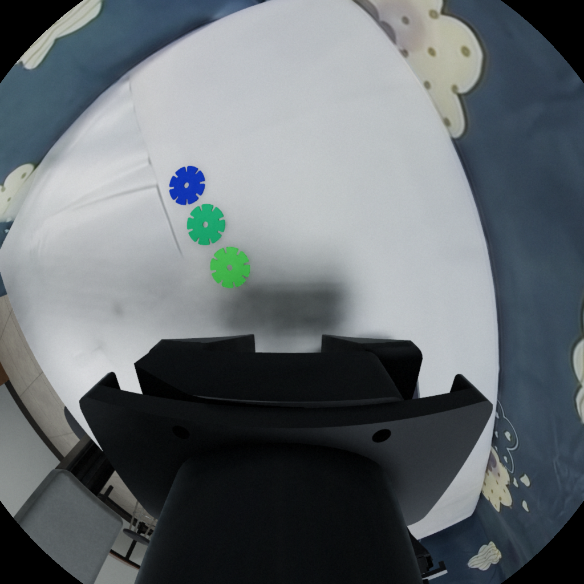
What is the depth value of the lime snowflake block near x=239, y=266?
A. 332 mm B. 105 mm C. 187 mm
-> C
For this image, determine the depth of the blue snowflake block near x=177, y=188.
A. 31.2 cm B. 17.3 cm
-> B
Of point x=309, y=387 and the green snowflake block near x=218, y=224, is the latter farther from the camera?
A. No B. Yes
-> B
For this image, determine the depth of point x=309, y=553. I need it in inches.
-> 0.8 in
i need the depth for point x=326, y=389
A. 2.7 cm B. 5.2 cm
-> B
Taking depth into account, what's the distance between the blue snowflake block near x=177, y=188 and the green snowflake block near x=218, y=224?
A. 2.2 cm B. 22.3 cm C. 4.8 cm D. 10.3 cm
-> C
